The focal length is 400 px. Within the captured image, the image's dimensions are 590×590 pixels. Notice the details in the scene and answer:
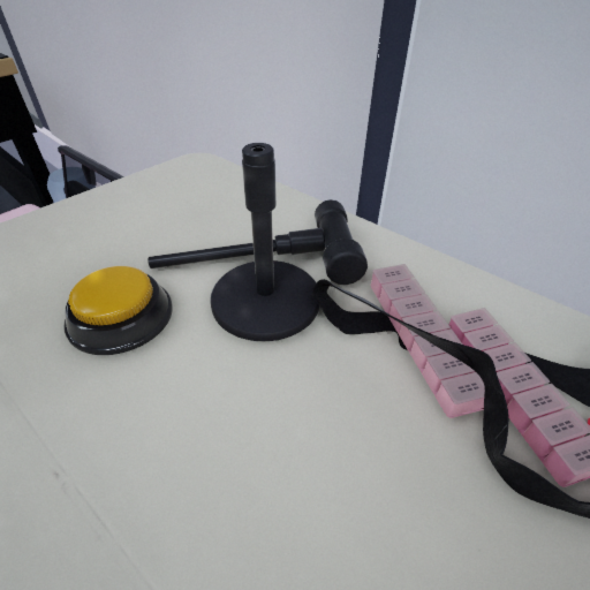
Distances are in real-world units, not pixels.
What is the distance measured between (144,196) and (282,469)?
0.378 m

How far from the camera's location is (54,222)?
0.450 metres

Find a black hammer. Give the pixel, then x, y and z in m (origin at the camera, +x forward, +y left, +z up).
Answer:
(352, 261), at (0.356, -0.050, 0.030)

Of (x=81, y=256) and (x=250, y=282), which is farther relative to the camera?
(x=81, y=256)

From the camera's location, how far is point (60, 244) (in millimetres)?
421

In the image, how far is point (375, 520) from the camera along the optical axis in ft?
0.758

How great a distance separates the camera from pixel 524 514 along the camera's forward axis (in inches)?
9.21

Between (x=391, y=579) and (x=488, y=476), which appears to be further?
(x=488, y=476)

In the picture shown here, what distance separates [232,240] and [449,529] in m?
0.317

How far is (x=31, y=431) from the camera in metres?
0.269

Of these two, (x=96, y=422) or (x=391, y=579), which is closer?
(x=391, y=579)

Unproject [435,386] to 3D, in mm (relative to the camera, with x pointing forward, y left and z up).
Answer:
(288, -100, -65)

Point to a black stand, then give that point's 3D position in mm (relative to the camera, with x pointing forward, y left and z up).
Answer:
(251, 297), at (346, 37, -2)

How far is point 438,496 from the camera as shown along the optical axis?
0.791 ft

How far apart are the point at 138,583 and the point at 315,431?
127 millimetres

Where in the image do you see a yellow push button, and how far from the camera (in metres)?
(105, 294), 0.317 metres

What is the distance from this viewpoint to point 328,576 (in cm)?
21.1

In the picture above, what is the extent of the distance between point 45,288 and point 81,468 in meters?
0.191

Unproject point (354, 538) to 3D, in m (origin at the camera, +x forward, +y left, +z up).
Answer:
(0.224, -0.033, -0.135)

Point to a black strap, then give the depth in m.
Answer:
(520, 479), 0.236 m

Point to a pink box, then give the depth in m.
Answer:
(455, 391), 0.271 m

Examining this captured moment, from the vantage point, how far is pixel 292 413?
0.280 m
